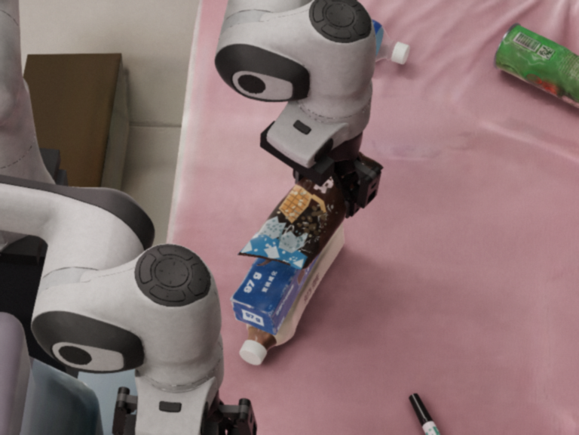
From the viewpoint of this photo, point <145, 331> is 2.11 m away.
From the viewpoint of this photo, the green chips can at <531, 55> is 3.00 m away.
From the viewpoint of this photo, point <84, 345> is 2.11 m away.
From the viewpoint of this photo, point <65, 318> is 2.11 m away.
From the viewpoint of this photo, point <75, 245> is 2.15 m away.
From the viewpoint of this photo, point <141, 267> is 2.09 m away.
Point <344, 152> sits 2.63 m from the camera.
